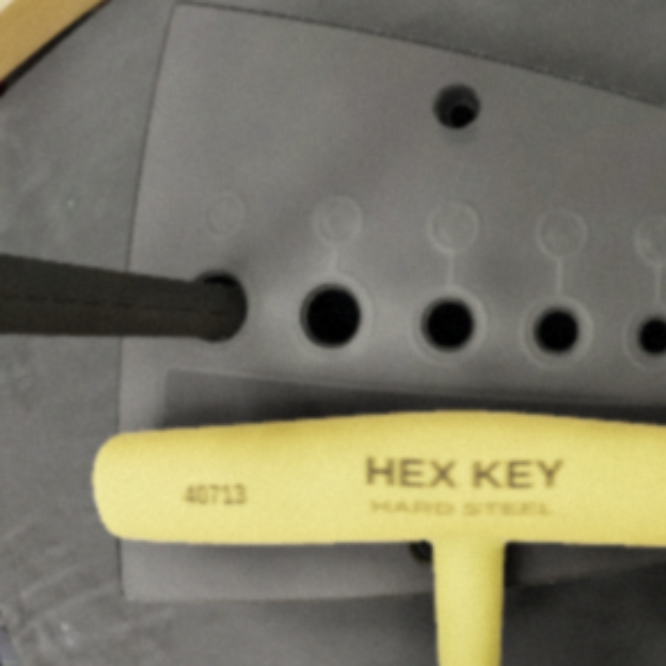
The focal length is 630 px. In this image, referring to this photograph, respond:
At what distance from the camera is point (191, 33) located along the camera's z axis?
0.398 feet

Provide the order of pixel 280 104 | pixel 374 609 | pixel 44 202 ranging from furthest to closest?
1. pixel 44 202
2. pixel 374 609
3. pixel 280 104

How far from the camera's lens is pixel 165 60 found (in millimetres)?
123

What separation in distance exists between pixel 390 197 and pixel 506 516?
5.8 cm

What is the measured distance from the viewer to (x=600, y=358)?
0.102 meters

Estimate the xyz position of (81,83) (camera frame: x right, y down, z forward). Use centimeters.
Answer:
(-9.1, -8.2, 19.7)

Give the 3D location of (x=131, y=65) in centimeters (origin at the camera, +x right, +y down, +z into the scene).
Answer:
(-6.9, -8.4, 18.8)

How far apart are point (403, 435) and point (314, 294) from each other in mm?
34

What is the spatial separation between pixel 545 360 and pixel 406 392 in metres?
0.025

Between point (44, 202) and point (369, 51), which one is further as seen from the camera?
point (44, 202)

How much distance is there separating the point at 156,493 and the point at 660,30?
14.6cm

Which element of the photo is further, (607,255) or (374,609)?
(374,609)

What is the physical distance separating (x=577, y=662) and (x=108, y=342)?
156mm

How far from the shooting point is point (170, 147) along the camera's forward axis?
0.122 meters

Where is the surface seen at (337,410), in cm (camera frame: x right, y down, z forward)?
(0.1, 1.4, 11.3)

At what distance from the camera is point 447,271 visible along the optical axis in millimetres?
108

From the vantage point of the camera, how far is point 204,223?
119mm

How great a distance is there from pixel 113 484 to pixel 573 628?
0.106m

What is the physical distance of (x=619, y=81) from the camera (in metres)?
0.127

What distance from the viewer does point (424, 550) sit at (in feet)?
0.373

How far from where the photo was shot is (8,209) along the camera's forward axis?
0.210m

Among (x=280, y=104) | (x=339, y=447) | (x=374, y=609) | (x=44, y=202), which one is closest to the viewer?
(x=339, y=447)

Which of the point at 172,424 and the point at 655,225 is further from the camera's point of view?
the point at 172,424
